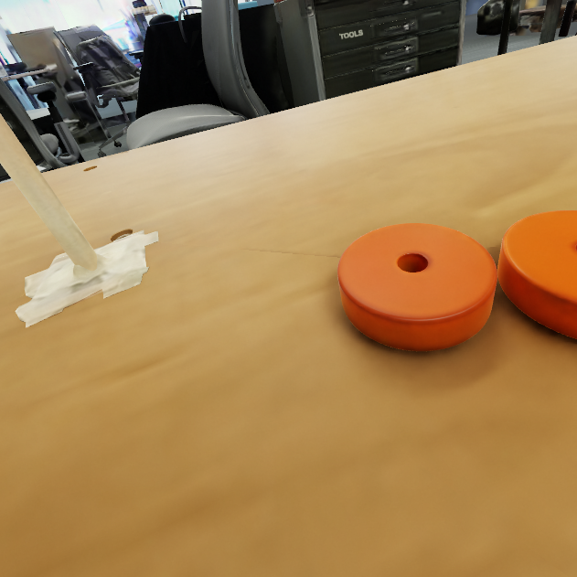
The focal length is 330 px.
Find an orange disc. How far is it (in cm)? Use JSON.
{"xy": [383, 288], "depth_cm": 7.3}
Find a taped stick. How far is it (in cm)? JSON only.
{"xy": [101, 269], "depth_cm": 11.5}
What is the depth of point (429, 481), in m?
0.05
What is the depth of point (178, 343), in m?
0.08
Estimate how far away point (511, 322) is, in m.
0.07
